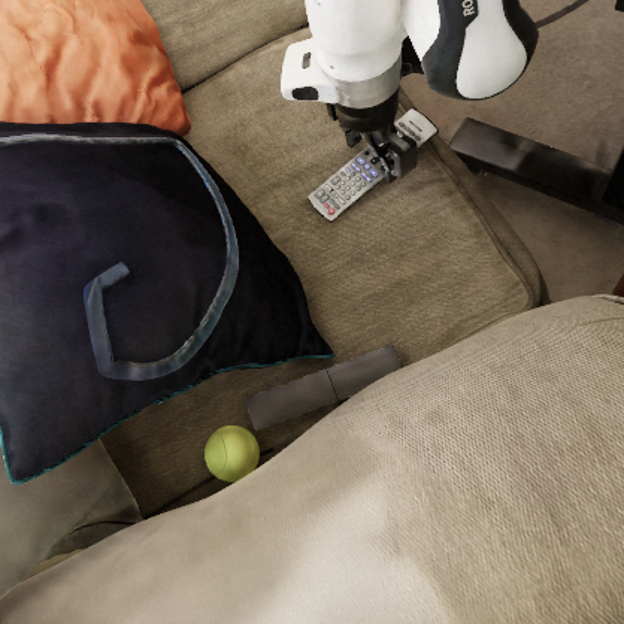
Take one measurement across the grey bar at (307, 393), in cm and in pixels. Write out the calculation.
Real size: about 18.9 cm
Edges: (249, 415), (399, 360)
Size in the image = sqrt((399 - 249)^2 + (415 - 360)^2) = 160 px
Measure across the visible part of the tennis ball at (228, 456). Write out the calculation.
Real size: about 6.3 cm
Edges: (212, 473), (252, 433)
Size in the image = sqrt((252 - 212)^2 + (473 - 433)^2) = 57 px
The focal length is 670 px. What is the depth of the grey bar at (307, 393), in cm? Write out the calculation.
Depth = focal length * real size / size in the image = 670 * 18.9 / 160 = 79.1 cm
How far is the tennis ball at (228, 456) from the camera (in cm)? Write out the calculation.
Depth = focal length * real size / size in the image = 670 * 6.3 / 57 = 74.1 cm
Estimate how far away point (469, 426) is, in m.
0.517
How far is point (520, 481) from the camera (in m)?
0.480
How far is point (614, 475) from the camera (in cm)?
46.6
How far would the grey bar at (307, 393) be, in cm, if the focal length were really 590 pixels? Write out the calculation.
Depth = focal length * real size / size in the image = 590 * 18.9 / 160 = 69.7 cm
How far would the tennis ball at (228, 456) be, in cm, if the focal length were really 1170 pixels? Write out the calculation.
Depth = focal length * real size / size in the image = 1170 * 6.3 / 57 = 129.3 cm
